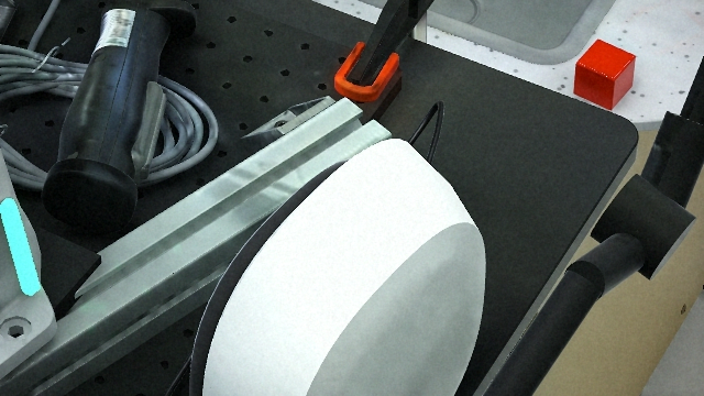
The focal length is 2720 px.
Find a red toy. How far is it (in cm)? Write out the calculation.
Position in the image: (594, 81)
Endpoints: (591, 102), (616, 47)
Apparent size = √((616 − 591)² + (102 − 47)²) = 60 px
Physical size ≈ 4.0 cm
Distance = focal length × physical size ÷ apparent size = 2720 × 4.0 ÷ 60 = 181.3 cm
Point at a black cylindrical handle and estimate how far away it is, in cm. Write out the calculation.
Position in the image: (134, 35)
Endpoints: (74, 96), (160, 124)
Apparent size = √((160 − 74)² + (124 − 96)²) = 90 px
Physical size ≈ 5.1 cm
Distance = focal length × physical size ÷ apparent size = 2720 × 5.1 ÷ 90 = 154.1 cm
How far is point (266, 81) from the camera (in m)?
1.605
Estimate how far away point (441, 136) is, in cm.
159.2
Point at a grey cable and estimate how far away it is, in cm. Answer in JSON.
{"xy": [183, 112], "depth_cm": 156.9}
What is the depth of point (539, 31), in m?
1.961
